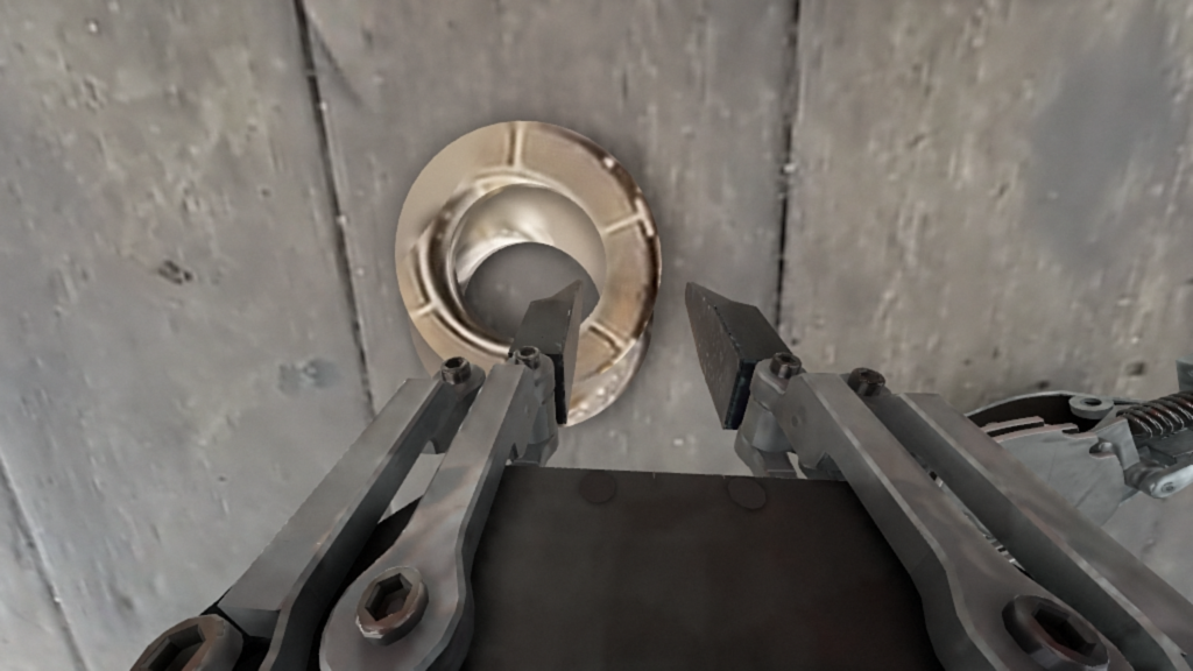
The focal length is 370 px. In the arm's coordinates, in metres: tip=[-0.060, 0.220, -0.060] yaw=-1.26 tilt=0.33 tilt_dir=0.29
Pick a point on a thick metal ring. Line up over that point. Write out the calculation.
Thick metal ring: pixel (626, 283)
Going straight down, the gripper lands at: (632, 286)
Error right in the image ≈ -0.003 m
Error up in the image ≈ 0.002 m
Image right, in the arm's axes = (cos(yaw), sin(yaw)) = (cos(-1.26), sin(-1.26)) = (0.306, -0.952)
Image up, in the arm's axes = (-sin(yaw), cos(yaw)) = (0.952, 0.306)
Move = error right * image right + error up * image up = -0.003 * (0.306, -0.952) + 0.002 * (0.952, 0.306) = (0.001, 0.003) m
New position = tip + move = (-0.060, 0.220) + (0.001, 0.003) = (-0.059, 0.223) m
Distance to move = sqrt(0.001^2 + 0.003^2) = 0.003 m
Lined up already (within 0.02 m)? 0.003 < 0.02, so yes
